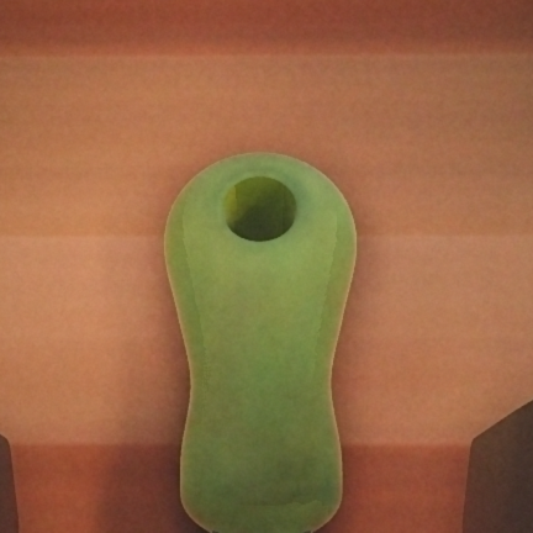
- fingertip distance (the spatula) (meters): 0.011
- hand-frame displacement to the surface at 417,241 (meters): 0.024 to the right, 0.008 up, 0.042 forward
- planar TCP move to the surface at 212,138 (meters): 0.004 to the left, 0.019 up
